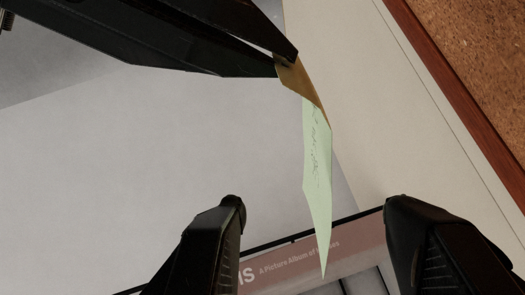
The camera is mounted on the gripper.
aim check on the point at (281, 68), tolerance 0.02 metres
No

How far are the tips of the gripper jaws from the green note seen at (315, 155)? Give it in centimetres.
3.5

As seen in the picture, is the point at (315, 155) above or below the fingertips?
Above

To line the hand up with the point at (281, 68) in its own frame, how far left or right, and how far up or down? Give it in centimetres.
0.8 to the left, 3.2 up

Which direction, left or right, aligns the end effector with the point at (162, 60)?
left

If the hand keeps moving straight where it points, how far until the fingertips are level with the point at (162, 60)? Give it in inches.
0.5

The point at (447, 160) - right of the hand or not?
Yes

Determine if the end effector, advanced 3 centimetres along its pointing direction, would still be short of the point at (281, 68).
No

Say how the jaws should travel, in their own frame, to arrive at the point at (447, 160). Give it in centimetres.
12.0 to the right, 7.7 down, 17.1 forward

